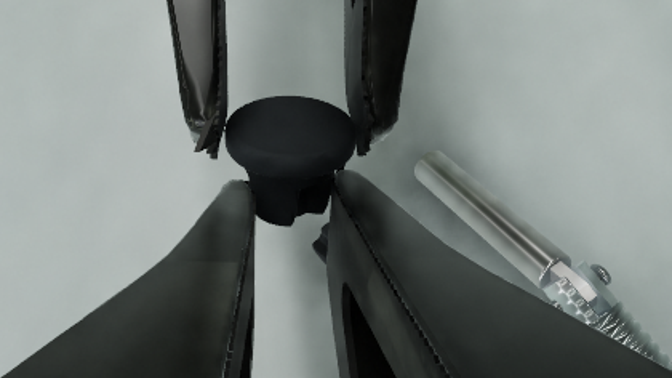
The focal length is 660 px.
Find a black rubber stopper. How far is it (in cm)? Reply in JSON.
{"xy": [284, 144], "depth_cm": 9.0}
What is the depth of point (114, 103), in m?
0.23
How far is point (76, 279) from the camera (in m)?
0.21
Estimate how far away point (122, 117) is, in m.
0.23
